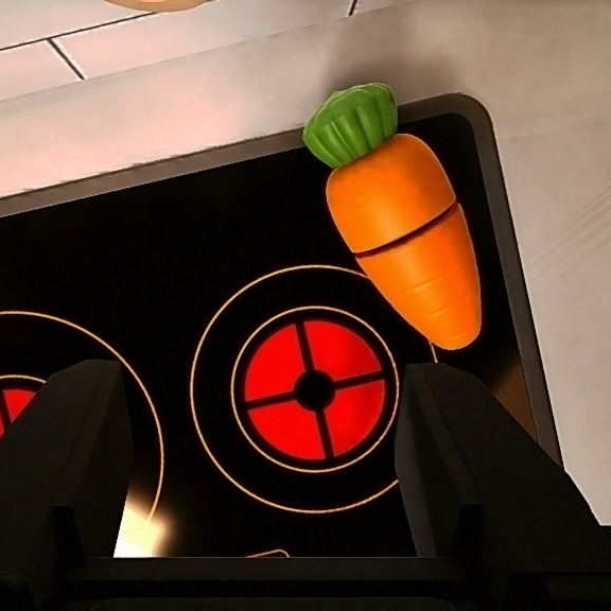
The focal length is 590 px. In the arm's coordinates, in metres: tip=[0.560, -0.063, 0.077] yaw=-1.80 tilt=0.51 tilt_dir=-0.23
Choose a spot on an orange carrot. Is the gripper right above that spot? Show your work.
Orange carrot: at (444, 295)
Where the gripper would land: (263, 344)
Gap right in the picture: about 0.056 m
Gap up in the picture: about 0.019 m
Picture right, in the arm's axes = (cos(yaw), sin(yaw)) = (cos(-1.80), sin(-1.80)) = (-0.227, -0.974)
Picture up, in the arm's axes = (-sin(yaw), cos(yaw)) = (0.974, -0.227)
Move = gap right * picture right + gap up * picture up = 0.056 * (-0.227, -0.974) + 0.019 * (0.974, -0.227) = (0.006, -0.059) m
New position = tip + move = (0.560, -0.063) + (0.006, -0.059) = (0.566, -0.122) m
Distance to move = sqrt(0.006^2 + (-0.059)^2) = 0.059 m
Lined up (within 0.02 m)? 0.059 >= 0.02, so no
